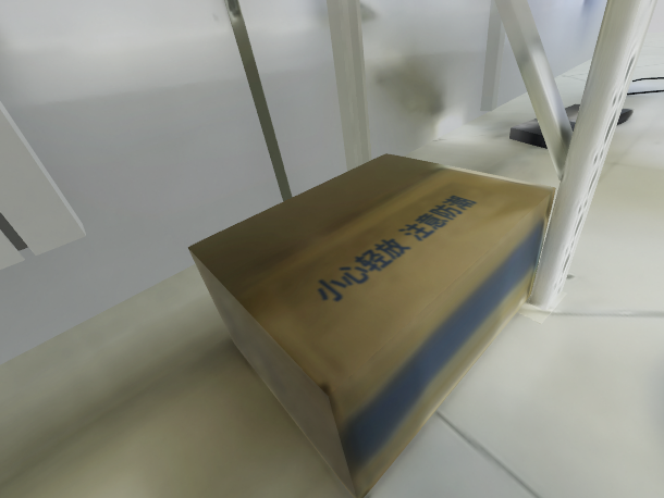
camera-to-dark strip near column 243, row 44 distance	0.55 metres
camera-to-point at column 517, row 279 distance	0.39 metres
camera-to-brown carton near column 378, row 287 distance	0.28 metres
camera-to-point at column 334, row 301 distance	0.27 metres
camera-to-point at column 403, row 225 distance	0.35 metres
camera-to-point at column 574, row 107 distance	1.06 metres
